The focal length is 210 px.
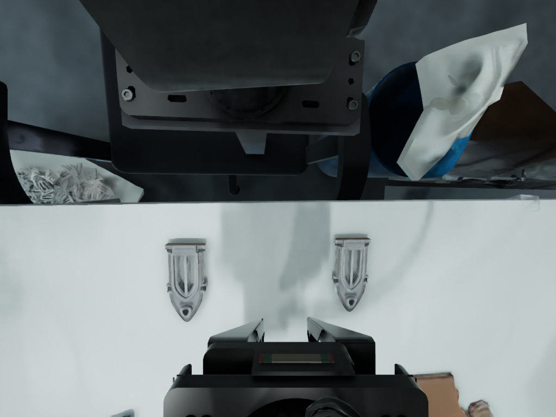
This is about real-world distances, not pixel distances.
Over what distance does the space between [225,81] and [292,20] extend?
30 mm

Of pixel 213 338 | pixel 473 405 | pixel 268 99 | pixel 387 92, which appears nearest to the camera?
pixel 213 338

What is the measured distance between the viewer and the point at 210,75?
0.071 meters

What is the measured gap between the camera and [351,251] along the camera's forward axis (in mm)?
208

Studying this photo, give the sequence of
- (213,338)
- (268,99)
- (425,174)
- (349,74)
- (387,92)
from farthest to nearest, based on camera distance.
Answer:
(387,92) > (425,174) > (349,74) > (268,99) > (213,338)

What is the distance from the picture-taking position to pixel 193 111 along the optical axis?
170mm

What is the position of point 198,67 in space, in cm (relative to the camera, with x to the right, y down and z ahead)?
(-2.5, -4.5, 6.6)

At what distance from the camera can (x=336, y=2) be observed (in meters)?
0.053

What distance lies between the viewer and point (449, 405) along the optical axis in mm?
247

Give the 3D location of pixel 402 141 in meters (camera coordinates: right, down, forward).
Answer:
(0.410, -0.220, 0.684)

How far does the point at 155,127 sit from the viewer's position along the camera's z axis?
0.604 ft

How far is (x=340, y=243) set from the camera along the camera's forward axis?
0.673ft

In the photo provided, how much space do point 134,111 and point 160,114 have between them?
20 millimetres

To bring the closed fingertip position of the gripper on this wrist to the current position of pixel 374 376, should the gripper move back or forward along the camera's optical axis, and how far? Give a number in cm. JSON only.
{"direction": "back", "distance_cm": 9.3}

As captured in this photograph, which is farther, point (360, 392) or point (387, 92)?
point (387, 92)

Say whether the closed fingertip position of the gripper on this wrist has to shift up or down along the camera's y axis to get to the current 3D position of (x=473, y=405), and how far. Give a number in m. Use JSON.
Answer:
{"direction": "down", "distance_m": 0.136}

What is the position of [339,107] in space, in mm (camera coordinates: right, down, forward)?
(54, -88, 180)

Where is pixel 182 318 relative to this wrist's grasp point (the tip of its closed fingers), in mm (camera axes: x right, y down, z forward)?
(-100, 4, 22)

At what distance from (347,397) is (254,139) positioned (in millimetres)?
304

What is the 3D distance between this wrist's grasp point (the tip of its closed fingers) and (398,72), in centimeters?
57.3

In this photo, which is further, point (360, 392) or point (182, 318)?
point (182, 318)

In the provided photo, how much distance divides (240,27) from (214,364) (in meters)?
0.133

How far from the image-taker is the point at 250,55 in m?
0.064

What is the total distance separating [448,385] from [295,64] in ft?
1.200

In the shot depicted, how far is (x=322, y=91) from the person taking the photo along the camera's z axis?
17.7 cm
